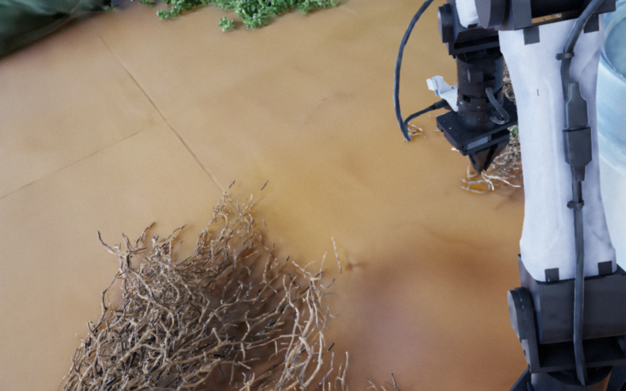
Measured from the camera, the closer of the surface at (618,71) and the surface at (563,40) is the surface at (563,40).
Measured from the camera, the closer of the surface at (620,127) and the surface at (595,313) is the surface at (595,313).
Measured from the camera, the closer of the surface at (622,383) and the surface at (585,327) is the surface at (585,327).
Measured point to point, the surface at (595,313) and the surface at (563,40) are 8.3 in apart.
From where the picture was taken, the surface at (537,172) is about 16.3 in away.
